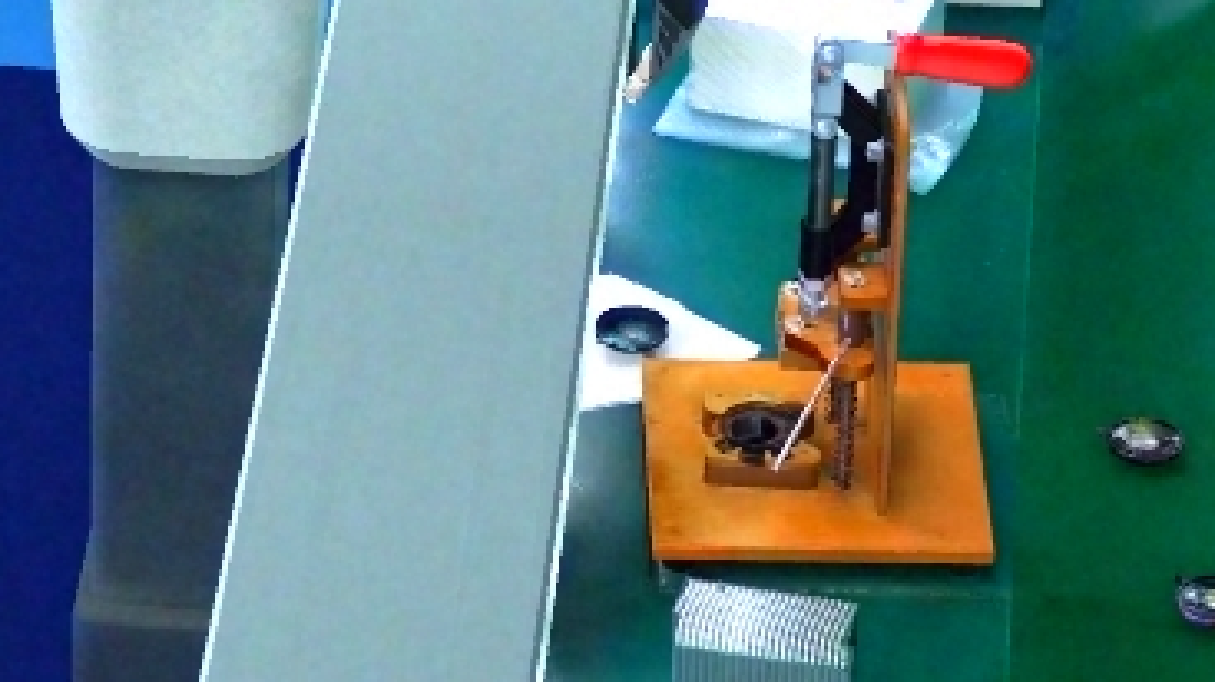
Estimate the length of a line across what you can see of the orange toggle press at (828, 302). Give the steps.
Real size ~ 29.3 cm
Endpoints: (810, 558), (849, 33)
Apparent size = sqrt((849 - 810)**2 + (558 - 33)**2) = 526 px
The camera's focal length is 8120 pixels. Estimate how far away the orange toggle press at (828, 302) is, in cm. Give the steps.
Depth = focal length * real size / apparent size = 8120 * 29.3 / 526 = 452.3 cm
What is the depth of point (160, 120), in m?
4.349
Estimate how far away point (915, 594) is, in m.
4.386
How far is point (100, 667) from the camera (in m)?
4.560
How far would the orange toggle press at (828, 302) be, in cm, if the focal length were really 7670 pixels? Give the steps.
Depth = focal length * real size / apparent size = 7670 * 29.3 / 526 = 427.2 cm
